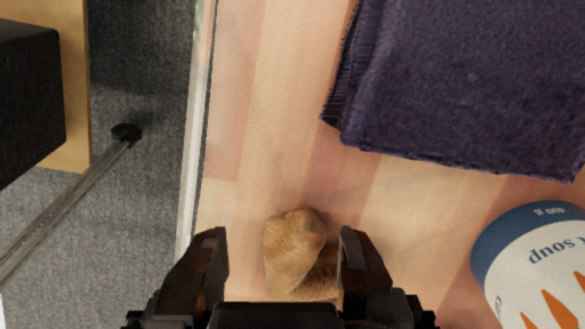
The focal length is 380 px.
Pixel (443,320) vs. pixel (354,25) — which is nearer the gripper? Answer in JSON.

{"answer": "pixel (354,25)"}

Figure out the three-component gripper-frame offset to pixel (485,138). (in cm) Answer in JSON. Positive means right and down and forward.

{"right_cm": 7.8, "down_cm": -4.4, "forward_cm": 1.0}

